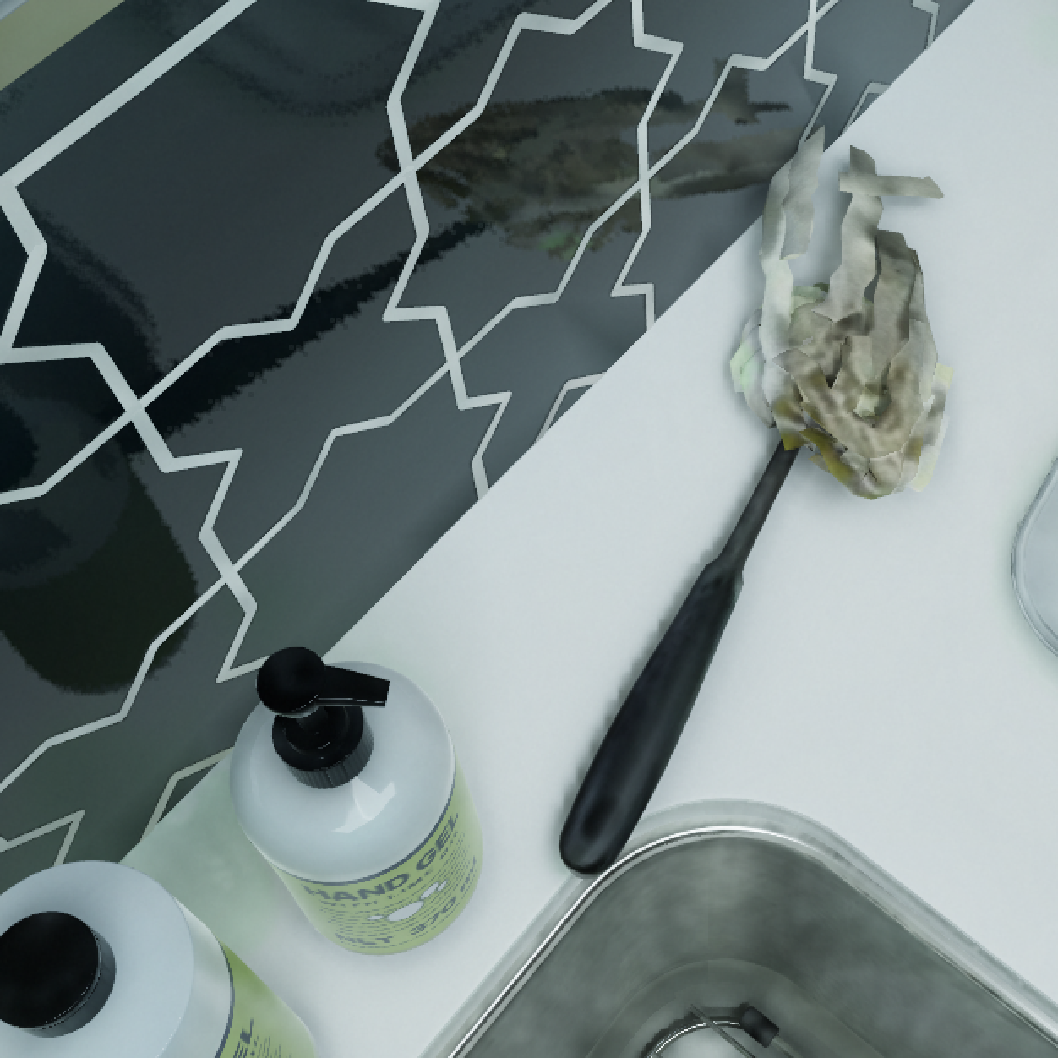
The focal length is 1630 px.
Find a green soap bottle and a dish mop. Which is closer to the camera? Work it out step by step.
Green soap bottle: pixel (401, 888), depth ≈ 51.5 cm
Dish mop: pixel (812, 352), depth ≈ 67.4 cm
Comparison: 51.5 < 67.4
Answer: green soap bottle
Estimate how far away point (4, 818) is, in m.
0.510
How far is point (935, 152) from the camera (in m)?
0.771
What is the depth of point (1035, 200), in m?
0.758
